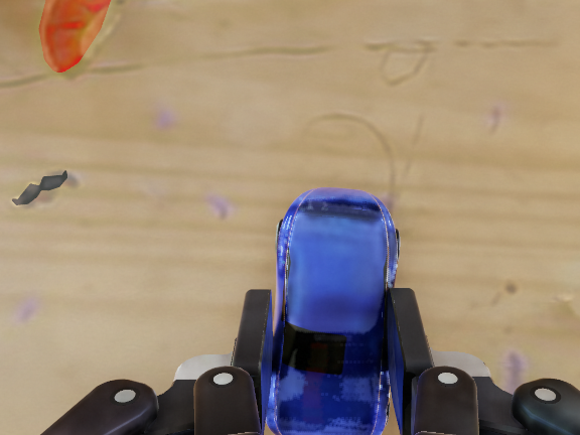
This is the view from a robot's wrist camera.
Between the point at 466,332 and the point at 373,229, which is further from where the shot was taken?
point at 466,332
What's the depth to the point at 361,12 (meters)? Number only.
0.26
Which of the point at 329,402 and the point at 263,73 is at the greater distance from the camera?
point at 263,73
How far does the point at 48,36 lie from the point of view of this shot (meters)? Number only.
0.26
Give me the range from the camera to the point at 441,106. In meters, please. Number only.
0.25
